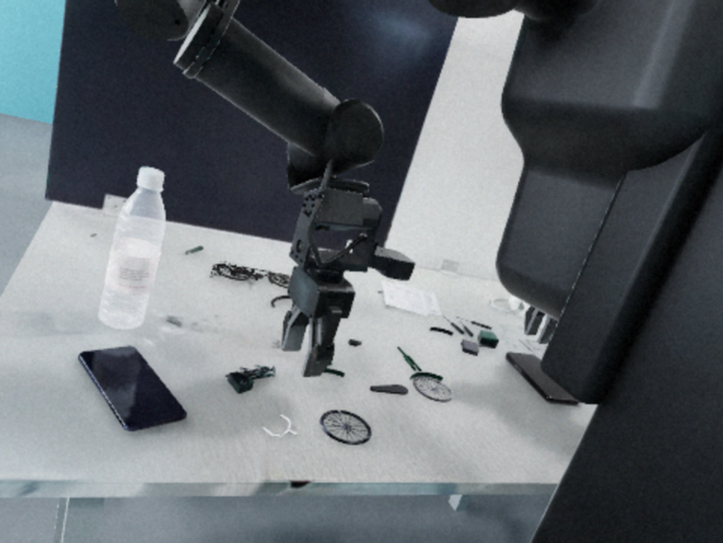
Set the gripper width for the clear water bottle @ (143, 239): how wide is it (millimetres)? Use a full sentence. Measured across, the clear water bottle @ (143, 239) comes to 62 millimeters.
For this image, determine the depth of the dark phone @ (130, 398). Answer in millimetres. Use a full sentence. The dark phone @ (130, 398) appears at a camera distance of 635 millimeters.
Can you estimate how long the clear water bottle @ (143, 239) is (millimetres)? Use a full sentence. Along its longest axis, the clear water bottle @ (143, 239) measures 205 millimeters.
